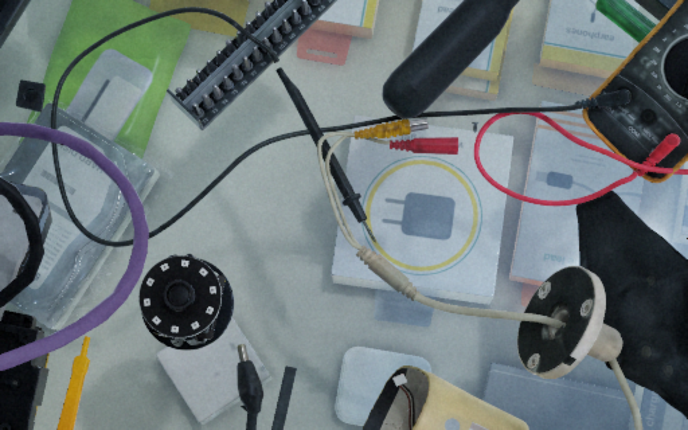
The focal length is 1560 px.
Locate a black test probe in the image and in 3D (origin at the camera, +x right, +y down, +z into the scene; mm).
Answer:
[355, 198], at (7, -10, 958)

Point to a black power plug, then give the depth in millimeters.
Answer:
[246,380], 934 millimeters

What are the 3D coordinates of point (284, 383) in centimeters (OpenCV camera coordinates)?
(-3.6, 10.2, 94.5)

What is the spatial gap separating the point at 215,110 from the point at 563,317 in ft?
0.82

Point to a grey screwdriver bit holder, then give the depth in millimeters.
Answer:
[247, 67], 972 millimeters

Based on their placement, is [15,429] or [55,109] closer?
[15,429]

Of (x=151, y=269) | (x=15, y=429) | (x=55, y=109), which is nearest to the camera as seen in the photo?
(x=15, y=429)

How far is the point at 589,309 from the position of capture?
0.89m

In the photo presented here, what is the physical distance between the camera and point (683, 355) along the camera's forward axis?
0.93 m

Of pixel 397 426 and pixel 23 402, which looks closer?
pixel 23 402

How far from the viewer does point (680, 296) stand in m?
0.94

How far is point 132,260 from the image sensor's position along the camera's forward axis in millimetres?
641

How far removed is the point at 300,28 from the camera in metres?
0.98

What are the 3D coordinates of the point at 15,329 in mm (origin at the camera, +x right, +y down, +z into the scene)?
(-161, 56, 760)

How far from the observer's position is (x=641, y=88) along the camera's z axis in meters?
0.93

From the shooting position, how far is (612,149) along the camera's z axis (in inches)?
36.88

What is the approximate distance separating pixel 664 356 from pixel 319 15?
0.986 ft

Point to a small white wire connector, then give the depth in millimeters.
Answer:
(399,380), 910 millimeters

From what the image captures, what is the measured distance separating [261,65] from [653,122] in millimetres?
245

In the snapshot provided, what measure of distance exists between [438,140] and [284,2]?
5.18 inches

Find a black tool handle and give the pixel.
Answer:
(461, 28)

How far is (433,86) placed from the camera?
3.110 feet
